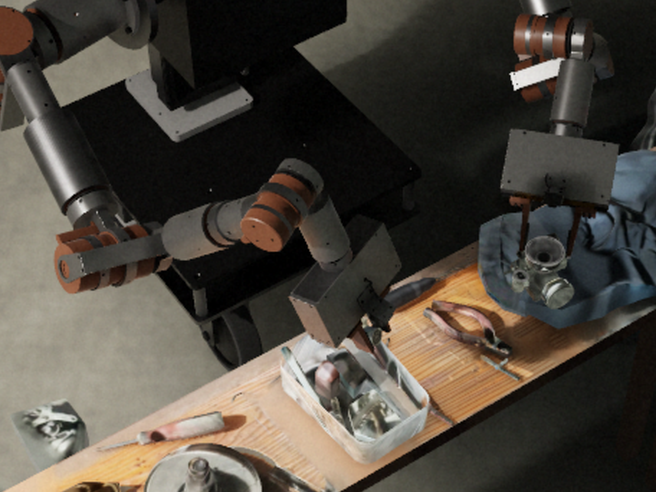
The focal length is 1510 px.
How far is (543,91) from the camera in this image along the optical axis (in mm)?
2356

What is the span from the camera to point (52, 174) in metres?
1.945

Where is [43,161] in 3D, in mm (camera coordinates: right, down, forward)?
(-369, -109, 1955)

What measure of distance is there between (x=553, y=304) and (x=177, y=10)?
706 mm

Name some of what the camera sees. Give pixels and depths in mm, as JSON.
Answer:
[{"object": "screwdriver", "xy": [205, 422], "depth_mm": 1977}, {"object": "red handled pliers", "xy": [505, 350], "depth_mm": 2065}]

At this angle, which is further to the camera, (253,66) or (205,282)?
(253,66)

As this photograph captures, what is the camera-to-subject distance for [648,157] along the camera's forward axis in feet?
7.525

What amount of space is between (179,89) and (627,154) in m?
0.835

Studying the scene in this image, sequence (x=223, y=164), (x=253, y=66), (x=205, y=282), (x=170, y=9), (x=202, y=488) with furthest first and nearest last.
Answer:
(x=253, y=66) > (x=223, y=164) > (x=205, y=282) > (x=170, y=9) > (x=202, y=488)

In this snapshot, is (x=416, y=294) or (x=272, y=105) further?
(x=272, y=105)

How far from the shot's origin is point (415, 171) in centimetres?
263.3

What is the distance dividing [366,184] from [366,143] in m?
0.104

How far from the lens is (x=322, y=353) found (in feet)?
6.839

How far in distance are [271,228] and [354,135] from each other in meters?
1.042

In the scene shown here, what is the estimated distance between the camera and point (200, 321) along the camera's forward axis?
2.529m

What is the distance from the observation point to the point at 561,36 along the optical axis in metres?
2.030

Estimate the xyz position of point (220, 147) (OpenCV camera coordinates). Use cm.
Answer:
(-19.1, -17.5, 268.4)

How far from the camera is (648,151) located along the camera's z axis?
2314mm
